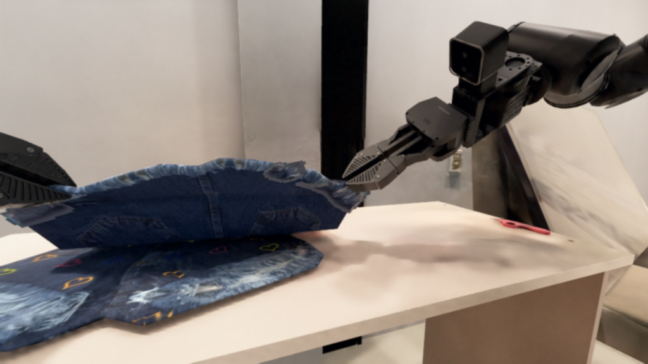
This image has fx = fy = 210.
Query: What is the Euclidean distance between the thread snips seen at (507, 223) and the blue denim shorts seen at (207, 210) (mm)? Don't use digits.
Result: six hundred forty-seven millimetres
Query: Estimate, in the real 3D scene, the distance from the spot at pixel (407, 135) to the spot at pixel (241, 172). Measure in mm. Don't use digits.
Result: two hundred fifty-one millimetres
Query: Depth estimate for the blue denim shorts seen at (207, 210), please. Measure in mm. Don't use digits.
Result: three hundred twenty-one millimetres
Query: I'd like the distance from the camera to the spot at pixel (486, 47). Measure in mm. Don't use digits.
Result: two hundred nine millimetres
